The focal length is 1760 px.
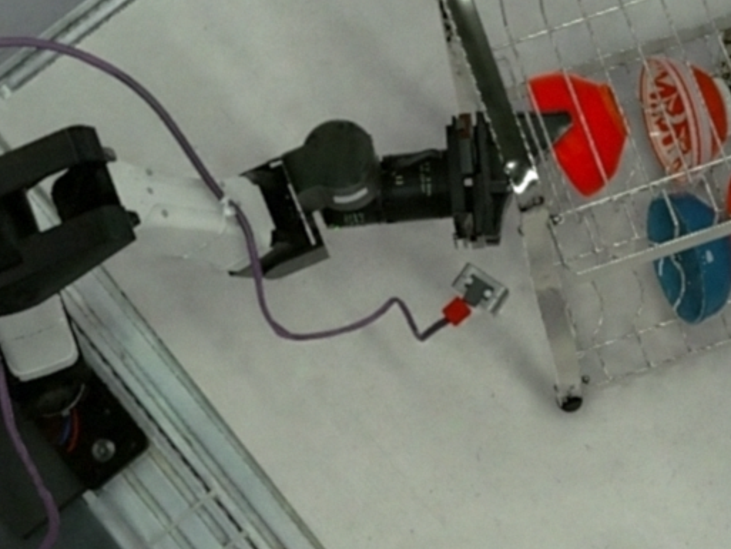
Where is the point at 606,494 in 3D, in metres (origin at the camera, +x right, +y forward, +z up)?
(0.213, 1.544, -0.194)

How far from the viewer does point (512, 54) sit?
1.661 meters

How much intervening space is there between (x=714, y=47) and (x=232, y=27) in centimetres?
46.0

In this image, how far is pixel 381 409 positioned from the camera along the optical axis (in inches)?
62.54

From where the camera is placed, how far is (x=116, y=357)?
5.412ft

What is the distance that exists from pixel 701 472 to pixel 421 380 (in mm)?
265

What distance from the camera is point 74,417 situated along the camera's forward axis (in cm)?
159.3

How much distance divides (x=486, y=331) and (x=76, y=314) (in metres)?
0.386

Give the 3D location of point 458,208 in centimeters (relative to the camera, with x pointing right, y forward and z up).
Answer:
(7.3, 138.7, 5.2)

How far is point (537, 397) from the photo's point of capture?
1.574m

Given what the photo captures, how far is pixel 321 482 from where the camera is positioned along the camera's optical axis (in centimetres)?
157.8

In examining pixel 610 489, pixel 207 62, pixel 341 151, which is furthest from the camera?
pixel 207 62

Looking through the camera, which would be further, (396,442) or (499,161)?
(396,442)

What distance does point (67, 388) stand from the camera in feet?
4.903

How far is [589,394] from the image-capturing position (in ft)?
5.146

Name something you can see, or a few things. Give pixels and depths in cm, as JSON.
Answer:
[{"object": "silver dish rack", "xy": [476, 79], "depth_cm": 121.1}]

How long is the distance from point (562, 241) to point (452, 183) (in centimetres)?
24.8

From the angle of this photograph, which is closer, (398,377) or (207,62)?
(398,377)
